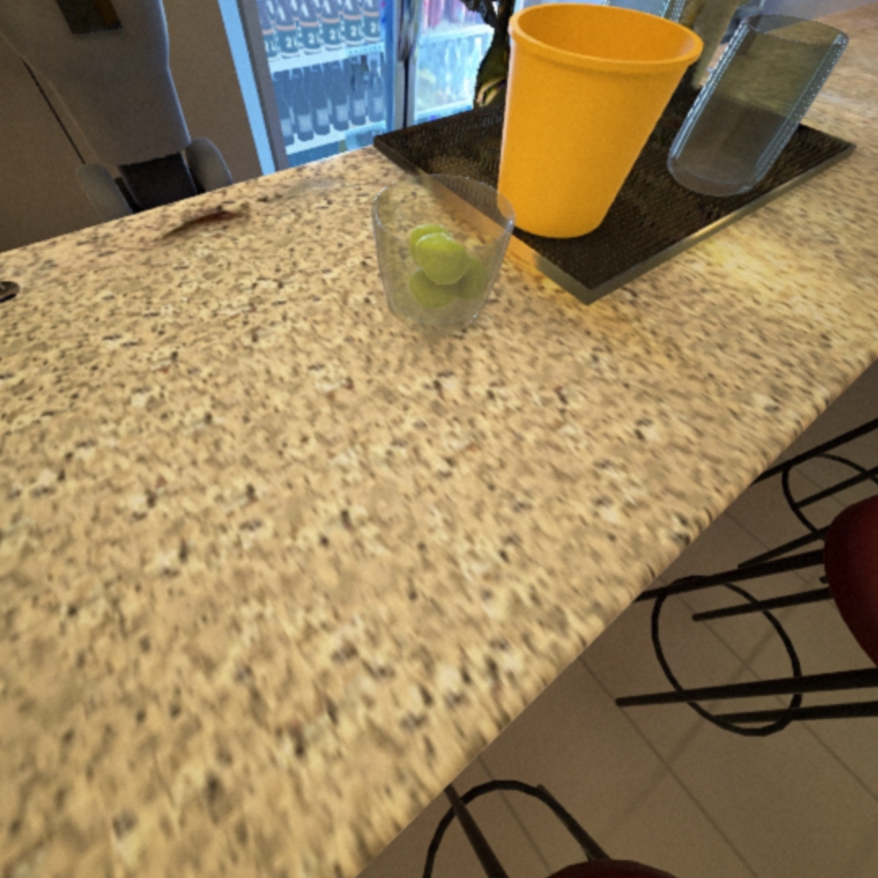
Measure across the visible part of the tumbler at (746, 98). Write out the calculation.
Physical size ≈ 8.0 cm
Endpoints: (709, 76), (794, 128)
Size in pixels = √((794 − 709)² + (128 − 76)²) = 100 px
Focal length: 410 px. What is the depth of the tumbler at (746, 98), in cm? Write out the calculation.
Distance from the camera = focal length × physical size / size in pixels = 410 × 8.0 / 100 = 32.8 cm
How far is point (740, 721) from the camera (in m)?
1.060
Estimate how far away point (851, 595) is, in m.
0.559
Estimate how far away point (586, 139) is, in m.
0.270
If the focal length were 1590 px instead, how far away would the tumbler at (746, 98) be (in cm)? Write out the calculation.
Distance from the camera = focal length × physical size / size in pixels = 1590 × 8.0 / 100 = 127.2 cm
